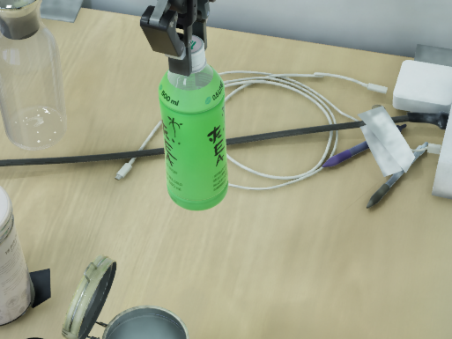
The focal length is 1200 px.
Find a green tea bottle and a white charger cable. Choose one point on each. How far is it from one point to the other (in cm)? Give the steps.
Green tea bottle: pixel (190, 139), depth ≈ 120.4 cm
White charger cable: pixel (253, 81), depth ≈ 166.9 cm
Gap in the image plane ≈ 13.5 cm
Depth gap = 166.9 - 120.4 = 46.5 cm
Total distance = sqrt(gap in the image plane^2 + depth gap^2) = sqrt(13.5^2 + 46.5^2) = 48.4 cm
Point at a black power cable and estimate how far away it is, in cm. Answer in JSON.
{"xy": [69, 158], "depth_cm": 157.1}
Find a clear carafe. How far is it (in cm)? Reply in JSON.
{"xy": [34, 73], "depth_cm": 148.6}
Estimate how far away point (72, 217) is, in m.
1.53
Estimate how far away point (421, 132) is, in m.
1.61
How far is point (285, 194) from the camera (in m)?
1.55
